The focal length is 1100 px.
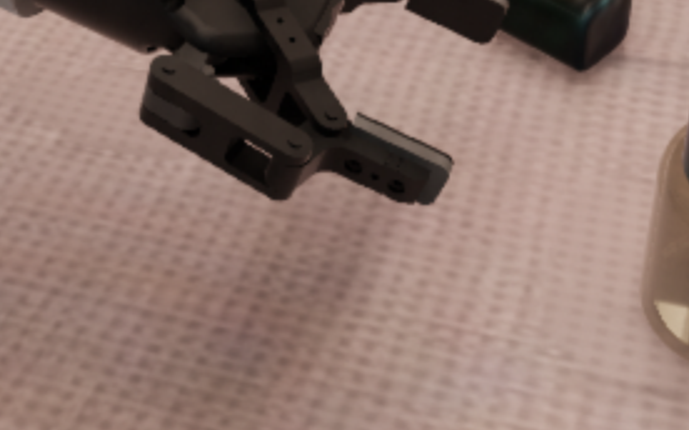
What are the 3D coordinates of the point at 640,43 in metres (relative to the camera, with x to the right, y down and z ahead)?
(0.160, -0.092, 0.583)

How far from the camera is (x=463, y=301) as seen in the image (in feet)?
1.565

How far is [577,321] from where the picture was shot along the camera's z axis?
0.465 m

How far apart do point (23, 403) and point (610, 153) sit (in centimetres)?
29.0

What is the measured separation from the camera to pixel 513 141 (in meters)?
0.541

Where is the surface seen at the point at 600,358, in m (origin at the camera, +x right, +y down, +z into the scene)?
(0.105, 0.059, 0.451)

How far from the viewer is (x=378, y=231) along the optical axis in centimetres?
50.9

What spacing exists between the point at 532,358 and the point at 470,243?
0.068 meters

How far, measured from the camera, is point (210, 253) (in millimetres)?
508

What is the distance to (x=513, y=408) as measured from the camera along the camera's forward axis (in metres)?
0.439

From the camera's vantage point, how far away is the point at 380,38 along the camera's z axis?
1.983 ft

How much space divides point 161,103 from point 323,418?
0.154m

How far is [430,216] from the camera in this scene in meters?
0.512

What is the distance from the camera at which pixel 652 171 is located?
51.9 centimetres

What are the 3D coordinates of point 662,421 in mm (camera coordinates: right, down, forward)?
(125, 80, 429)
